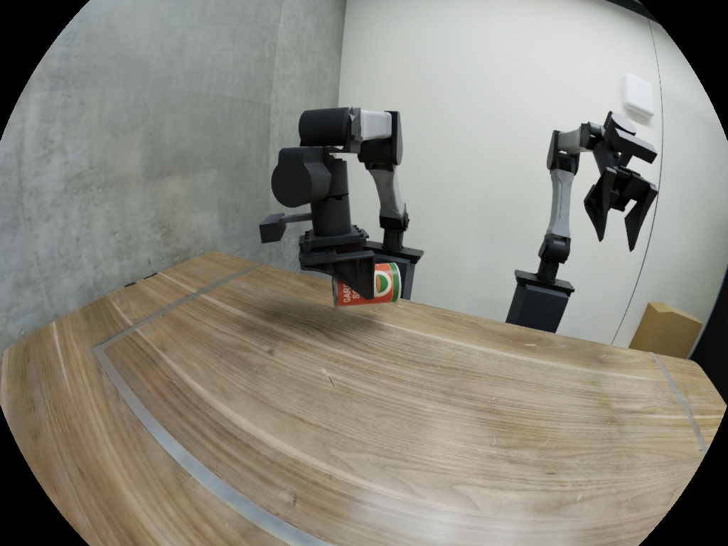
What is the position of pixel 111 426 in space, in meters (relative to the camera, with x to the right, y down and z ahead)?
(-0.308, 0.186, 0.180)

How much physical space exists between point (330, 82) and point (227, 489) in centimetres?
151.2

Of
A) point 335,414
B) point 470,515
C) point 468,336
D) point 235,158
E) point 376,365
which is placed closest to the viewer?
point 470,515

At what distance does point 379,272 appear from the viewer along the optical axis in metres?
0.410

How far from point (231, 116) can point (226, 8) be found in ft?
1.359

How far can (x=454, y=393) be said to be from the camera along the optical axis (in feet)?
1.031

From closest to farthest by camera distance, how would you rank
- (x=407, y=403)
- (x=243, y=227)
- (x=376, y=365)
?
(x=407, y=403) < (x=376, y=365) < (x=243, y=227)

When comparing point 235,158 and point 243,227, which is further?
point 243,227

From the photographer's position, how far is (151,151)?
1.610ft

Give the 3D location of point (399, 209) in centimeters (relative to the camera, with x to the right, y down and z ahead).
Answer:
(10.0, -17.7, 72.4)

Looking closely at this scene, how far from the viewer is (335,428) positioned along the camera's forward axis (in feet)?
0.852

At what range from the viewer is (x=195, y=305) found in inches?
18.36

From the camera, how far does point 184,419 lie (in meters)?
0.231

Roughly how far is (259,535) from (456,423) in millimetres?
243

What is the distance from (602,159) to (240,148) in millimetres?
1001

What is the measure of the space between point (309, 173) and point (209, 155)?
633 millimetres

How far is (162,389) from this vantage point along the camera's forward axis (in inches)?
10.24

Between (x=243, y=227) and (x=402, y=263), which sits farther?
(x=243, y=227)

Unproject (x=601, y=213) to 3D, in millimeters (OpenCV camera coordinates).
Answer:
(401, -100, 316)

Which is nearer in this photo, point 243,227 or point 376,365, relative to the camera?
point 376,365

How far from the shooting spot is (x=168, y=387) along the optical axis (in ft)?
0.874

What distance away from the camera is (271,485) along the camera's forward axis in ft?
0.602

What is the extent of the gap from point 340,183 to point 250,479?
1.191 ft
